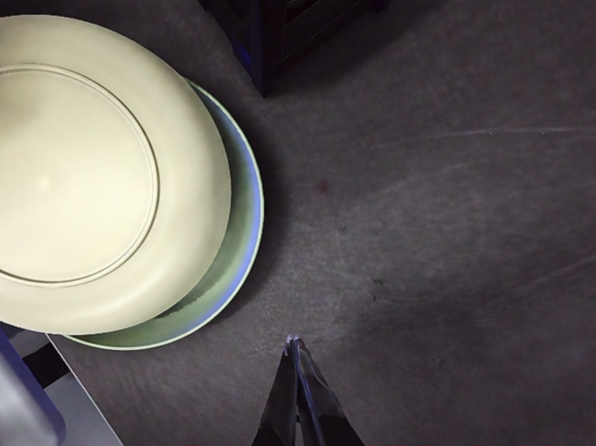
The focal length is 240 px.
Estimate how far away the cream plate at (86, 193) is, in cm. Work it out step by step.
Actual span ≈ 17.5 cm
Edge pixels: (83, 20), (83, 334)
Span in the image = 334 − 20 = 314 px
Depth = focal length × actual span ÷ span in the image = 240 × 17.5 ÷ 314 = 13.4 cm
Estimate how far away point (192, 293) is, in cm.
18.7
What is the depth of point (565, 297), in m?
0.19
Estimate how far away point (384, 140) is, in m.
0.18
